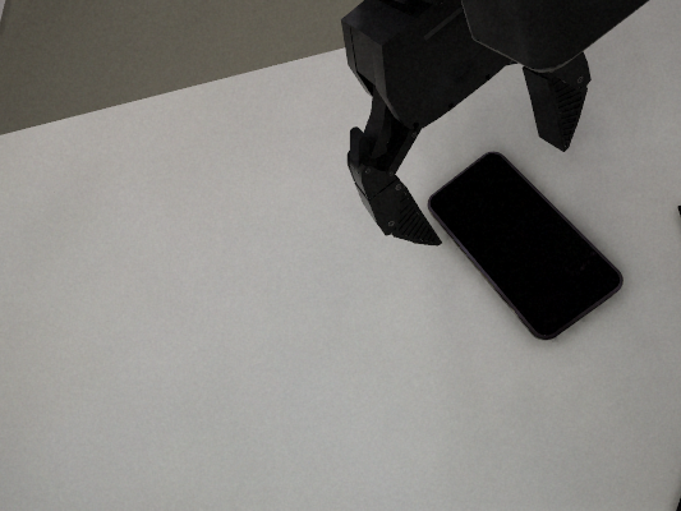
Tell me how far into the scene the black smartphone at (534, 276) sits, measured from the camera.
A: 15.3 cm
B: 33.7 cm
B
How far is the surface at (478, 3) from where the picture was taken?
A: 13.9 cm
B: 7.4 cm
A
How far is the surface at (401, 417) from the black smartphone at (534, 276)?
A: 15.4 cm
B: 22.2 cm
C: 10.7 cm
A
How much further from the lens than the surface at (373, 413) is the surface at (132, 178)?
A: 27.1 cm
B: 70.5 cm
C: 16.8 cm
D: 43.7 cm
C
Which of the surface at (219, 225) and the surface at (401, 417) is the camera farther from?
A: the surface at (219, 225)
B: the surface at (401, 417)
A
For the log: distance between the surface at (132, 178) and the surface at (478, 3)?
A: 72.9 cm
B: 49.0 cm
B
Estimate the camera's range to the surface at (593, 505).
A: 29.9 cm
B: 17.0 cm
A
